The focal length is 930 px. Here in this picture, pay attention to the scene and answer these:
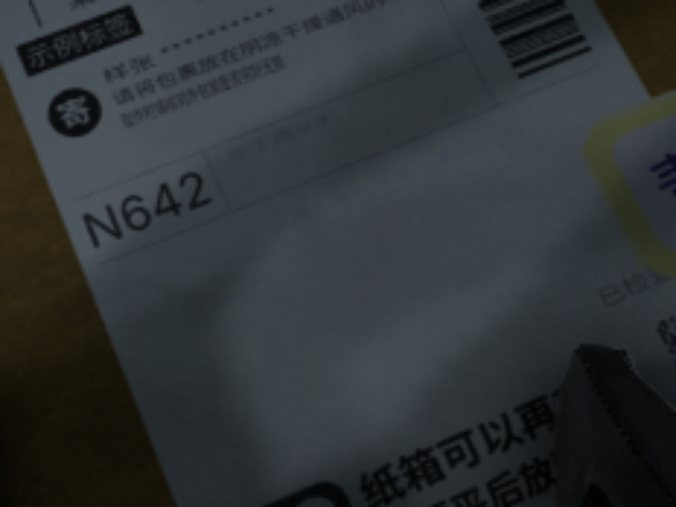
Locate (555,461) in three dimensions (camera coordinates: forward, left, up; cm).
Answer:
(10.7, -2.4, -2.4)

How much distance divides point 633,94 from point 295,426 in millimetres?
61

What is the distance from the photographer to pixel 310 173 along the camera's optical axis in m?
0.116

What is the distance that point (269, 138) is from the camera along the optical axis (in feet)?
0.383

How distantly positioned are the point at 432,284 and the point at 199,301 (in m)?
0.028

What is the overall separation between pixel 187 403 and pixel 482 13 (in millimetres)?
64

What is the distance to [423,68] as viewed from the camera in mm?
121

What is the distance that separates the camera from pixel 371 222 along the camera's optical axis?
11.5 centimetres

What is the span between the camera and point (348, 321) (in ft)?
0.364

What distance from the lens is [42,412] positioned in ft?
0.344

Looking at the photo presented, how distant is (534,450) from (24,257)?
6.4cm

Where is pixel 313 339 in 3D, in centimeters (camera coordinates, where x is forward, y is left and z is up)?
(11.0, 0.3, -1.0)

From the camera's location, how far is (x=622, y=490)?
8.7 cm

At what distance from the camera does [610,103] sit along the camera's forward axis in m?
0.122

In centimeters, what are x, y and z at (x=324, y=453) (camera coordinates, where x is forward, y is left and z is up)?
(10.6, 0.2, -2.3)

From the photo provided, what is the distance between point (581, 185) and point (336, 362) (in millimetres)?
38

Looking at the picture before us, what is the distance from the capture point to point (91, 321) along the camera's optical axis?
0.356ft
